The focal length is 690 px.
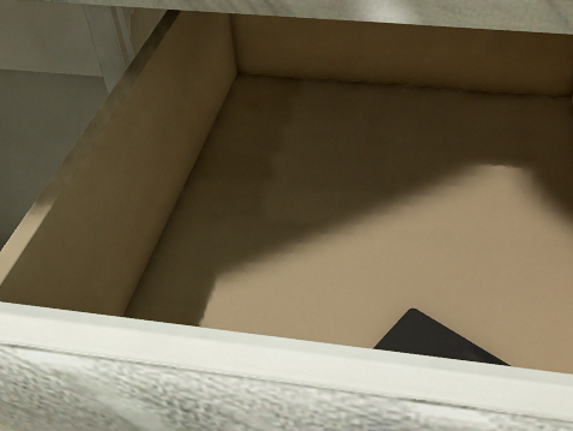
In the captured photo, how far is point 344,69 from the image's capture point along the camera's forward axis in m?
0.557

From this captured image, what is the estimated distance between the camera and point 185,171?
0.483 m

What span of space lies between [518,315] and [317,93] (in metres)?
0.253

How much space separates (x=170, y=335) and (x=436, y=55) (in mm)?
379

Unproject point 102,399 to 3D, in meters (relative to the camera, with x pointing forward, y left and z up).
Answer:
(0.242, 0.063, -0.063)

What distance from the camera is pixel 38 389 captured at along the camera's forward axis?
0.246 metres

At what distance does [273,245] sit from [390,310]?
87 mm

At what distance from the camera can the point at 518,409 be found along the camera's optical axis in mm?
199

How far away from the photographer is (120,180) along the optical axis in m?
0.383

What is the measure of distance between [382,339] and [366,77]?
0.255 metres

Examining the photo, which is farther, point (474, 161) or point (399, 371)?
point (474, 161)

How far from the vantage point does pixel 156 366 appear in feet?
0.722

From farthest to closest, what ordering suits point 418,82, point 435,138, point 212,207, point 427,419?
point 418,82, point 435,138, point 212,207, point 427,419

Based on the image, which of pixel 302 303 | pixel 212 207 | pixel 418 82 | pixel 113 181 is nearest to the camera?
pixel 113 181

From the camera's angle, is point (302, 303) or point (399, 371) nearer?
point (399, 371)

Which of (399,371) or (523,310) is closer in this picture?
(399,371)

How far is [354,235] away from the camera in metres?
0.440

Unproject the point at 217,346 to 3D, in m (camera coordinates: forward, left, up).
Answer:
(0.222, 0.022, -0.041)

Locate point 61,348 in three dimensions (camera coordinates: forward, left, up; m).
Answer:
(0.226, 0.071, -0.042)

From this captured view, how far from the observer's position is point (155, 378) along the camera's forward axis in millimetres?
225

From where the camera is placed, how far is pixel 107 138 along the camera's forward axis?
362 mm

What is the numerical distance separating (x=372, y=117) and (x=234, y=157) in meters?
0.112

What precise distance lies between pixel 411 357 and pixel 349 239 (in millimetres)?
226
